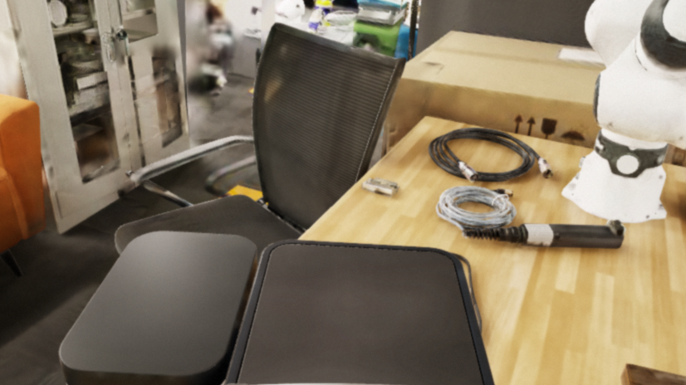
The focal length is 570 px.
Question: Find the depth of the point at x=570, y=155.
a) 130.8 centimeters b) 208.7 centimeters c) 333.0 centimeters
Answer: a)

Question: What is the depth value of the black coiled cable at x=472, y=177?
a) 55.2 centimeters b) 79.7 centimeters c) 38.2 centimeters d) 115.2 centimeters
Answer: d)

Question: Say the depth of the black cylindrical handle at x=611, y=234.
a) 150.2 centimeters b) 241.1 centimeters c) 93.5 centimeters d) 387.0 centimeters
Answer: c)

Question: I'd like the distance from the camera to the grey coiled cable at x=467, y=217.
a) 49.6 centimeters b) 97.1 centimeters
Answer: b)

Question: How far is the black cylindrical handle at x=611, y=234 away from the point at x=170, y=158?
a) 66.5 centimeters b) 104.6 centimeters
Answer: b)

